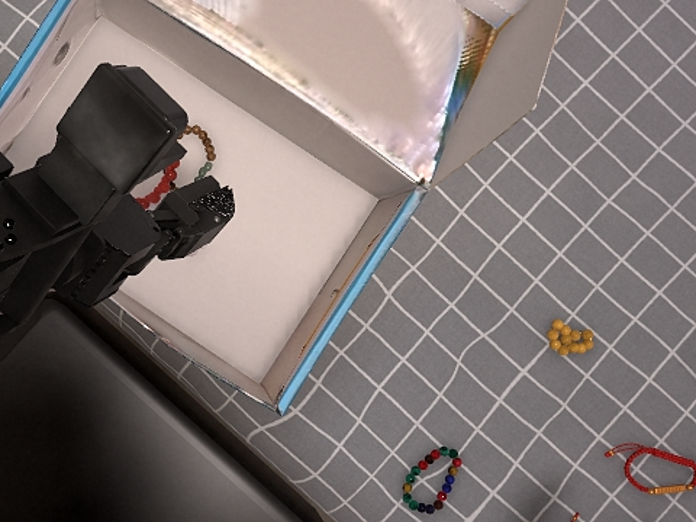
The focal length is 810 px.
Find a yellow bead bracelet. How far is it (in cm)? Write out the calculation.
Position in the image: (573, 335)
Edges: (548, 333), (592, 347)
Size in pixels = sqrt((592 - 548)**2 + (347 - 333)**2) = 46 px
Actual size ~ 4.7 cm
Distance from the camera = focal length * actual size / size in pixels = 810 * 4.7 / 46 = 82.8 cm
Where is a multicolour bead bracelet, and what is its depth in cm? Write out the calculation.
Position in the image: (447, 451)
Edges: (417, 510), (444, 446)
Size in pixels = sqrt((444 - 417)**2 + (510 - 446)**2) = 69 px
Actual size ~ 6.9 cm
Distance from the camera = focal length * actual size / size in pixels = 810 * 6.9 / 69 = 81.0 cm
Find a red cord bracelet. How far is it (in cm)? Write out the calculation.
Position in the image: (648, 451)
Edges: (643, 491), (656, 448)
Size in pixels = sqrt((656 - 643)**2 + (491 - 448)**2) = 45 px
Actual size ~ 4.7 cm
Distance from the camera = focal length * actual size / size in pixels = 810 * 4.7 / 45 = 84.6 cm
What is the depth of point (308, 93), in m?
0.709
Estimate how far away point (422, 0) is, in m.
0.824
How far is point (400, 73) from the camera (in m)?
0.770
